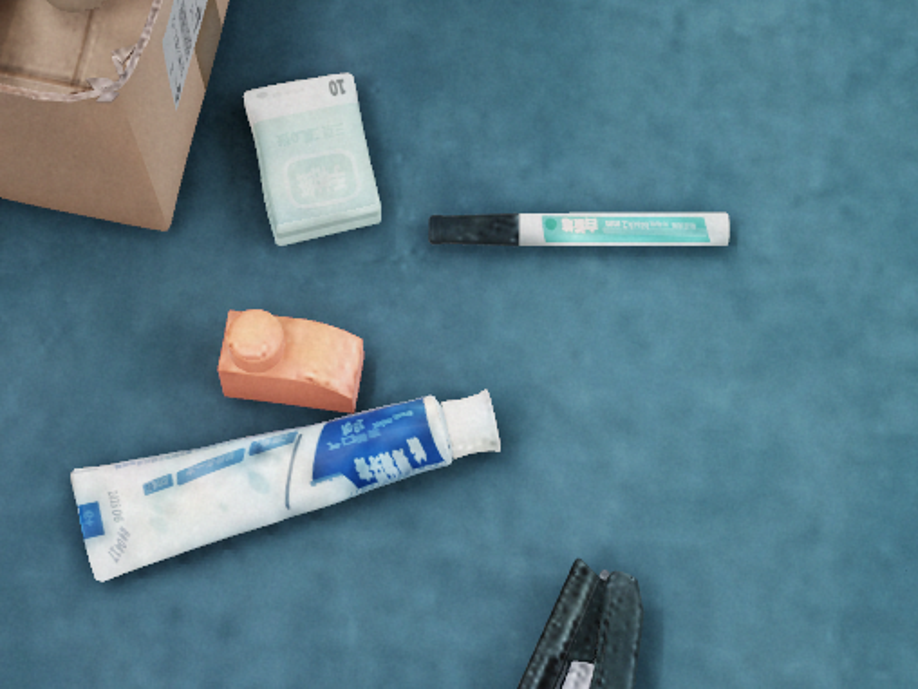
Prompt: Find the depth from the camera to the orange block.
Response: 1.35 m

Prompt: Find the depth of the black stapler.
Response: 1.31 m

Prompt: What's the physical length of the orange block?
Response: 0.07 m

